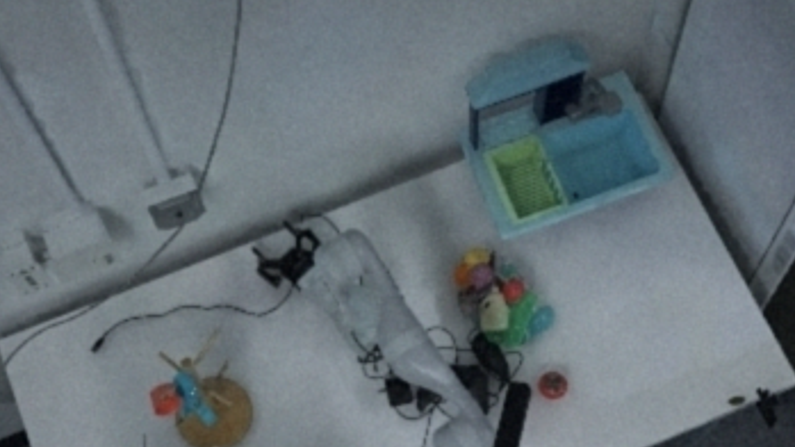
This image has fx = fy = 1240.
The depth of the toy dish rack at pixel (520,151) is 2.72 metres.
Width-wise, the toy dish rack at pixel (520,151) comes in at 0.13 metres.
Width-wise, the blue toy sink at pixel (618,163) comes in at 0.40 metres.
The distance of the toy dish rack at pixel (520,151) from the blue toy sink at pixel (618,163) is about 0.24 metres.
